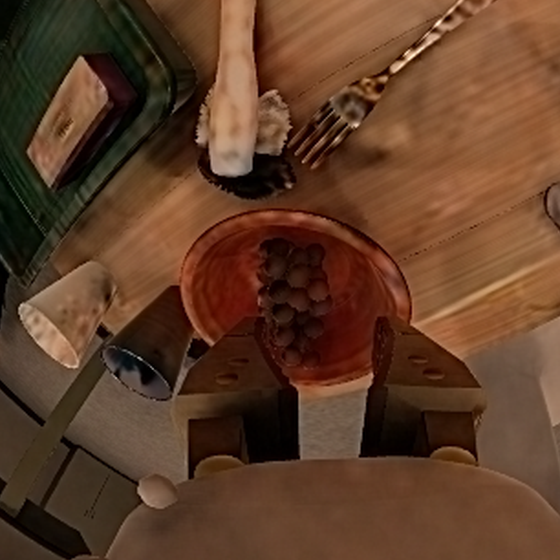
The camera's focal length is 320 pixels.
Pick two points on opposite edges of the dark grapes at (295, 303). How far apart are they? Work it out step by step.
Physical size ≈ 5.4 cm
Opposite edges: (258, 303), (332, 303)
Apparent size = 332 - 258 = 74 px
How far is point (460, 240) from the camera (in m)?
0.24
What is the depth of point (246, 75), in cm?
17.3
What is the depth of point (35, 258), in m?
0.24
